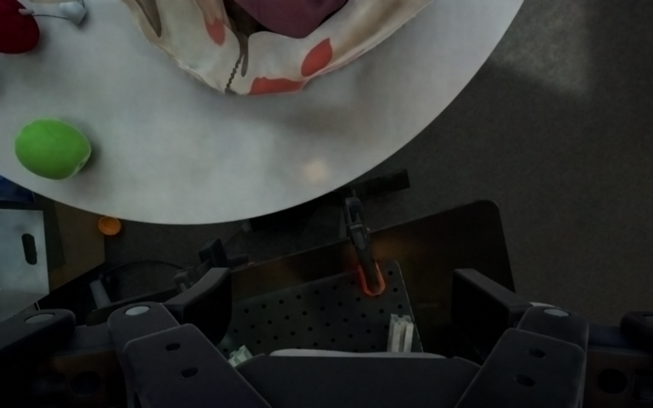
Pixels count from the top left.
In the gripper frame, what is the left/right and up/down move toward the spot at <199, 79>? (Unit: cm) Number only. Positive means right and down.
[-15.6, -16.2]
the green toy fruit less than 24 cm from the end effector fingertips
no
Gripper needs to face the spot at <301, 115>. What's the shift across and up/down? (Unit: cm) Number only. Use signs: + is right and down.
[-4.0, -13.0]
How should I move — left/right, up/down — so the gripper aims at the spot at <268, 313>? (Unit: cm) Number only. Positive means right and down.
[-8.5, 13.9]
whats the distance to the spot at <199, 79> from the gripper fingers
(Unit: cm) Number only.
33.6
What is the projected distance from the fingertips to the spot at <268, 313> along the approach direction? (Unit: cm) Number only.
28.9
